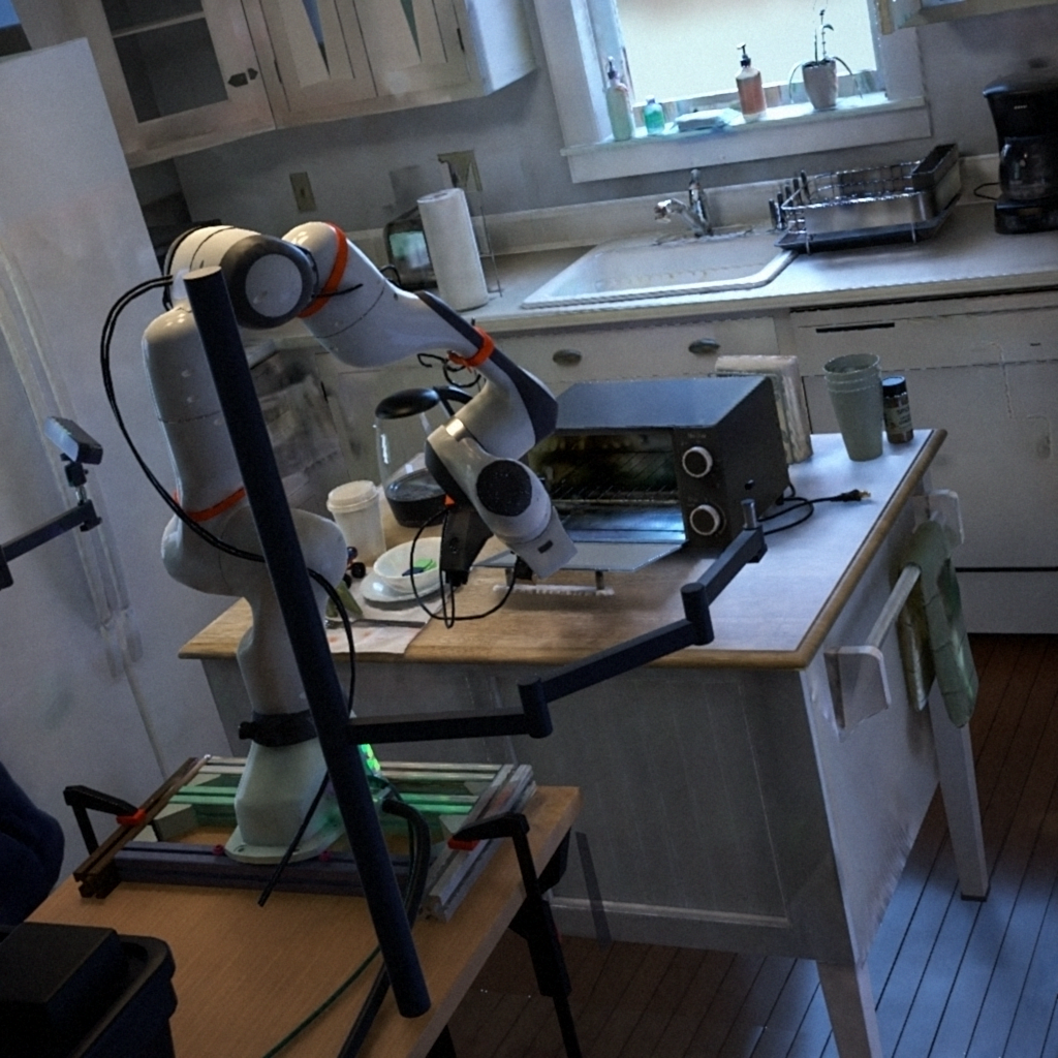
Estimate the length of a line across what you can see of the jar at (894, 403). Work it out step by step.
Physical span ≈ 11.0 cm
Edges: (891, 377), (901, 444)
Span in the image = √((901 − 891)² + (444 − 377)²) = 68 px
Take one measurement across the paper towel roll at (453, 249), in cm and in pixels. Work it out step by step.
Physical span ≈ 30.1 cm
Edges: (439, 191), (468, 311)
Span in the image = √((468 − 439)² + (311 − 191)²) = 123 px
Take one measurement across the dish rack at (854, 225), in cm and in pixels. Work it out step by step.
Physical span ≈ 46.3 cm
Edges: (770, 217), (959, 198)
Span in the image = √((959 − 770)² + (217 − 198)²) = 190 px
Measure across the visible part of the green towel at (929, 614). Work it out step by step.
Physical span ≈ 30.5 cm
Edges: (913, 533), (951, 723)
Span in the image = √((951 − 913)² + (723 − 533)²) = 194 px
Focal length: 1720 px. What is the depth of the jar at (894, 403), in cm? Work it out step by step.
Depth = focal length × physical span / span in the image = 1720 × 11.0 / 68 = 278.2 cm
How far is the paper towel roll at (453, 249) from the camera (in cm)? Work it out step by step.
Depth = focal length × physical span / span in the image = 1720 × 30.1 / 123 = 420.9 cm
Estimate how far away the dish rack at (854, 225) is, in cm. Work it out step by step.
Depth = focal length × physical span / span in the image = 1720 × 46.3 / 190 = 419.1 cm
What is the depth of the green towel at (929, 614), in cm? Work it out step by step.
Depth = focal length × physical span / span in the image = 1720 × 30.5 / 194 = 270.4 cm
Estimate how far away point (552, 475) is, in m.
2.74
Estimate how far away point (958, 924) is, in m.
3.10
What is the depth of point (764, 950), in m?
2.49
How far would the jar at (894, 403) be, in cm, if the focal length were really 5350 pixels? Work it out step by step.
Depth = focal length × physical span / span in the image = 5350 × 11.0 / 68 = 865.4 cm
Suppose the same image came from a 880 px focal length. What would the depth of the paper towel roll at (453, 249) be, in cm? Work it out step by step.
Depth = focal length × physical span / span in the image = 880 × 30.1 / 123 = 215.3 cm
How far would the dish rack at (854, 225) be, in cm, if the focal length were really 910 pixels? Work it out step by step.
Depth = focal length × physical span / span in the image = 910 × 46.3 / 190 = 221.8 cm
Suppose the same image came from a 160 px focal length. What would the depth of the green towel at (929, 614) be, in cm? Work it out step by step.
Depth = focal length × physical span / span in the image = 160 × 30.5 / 194 = 25.2 cm
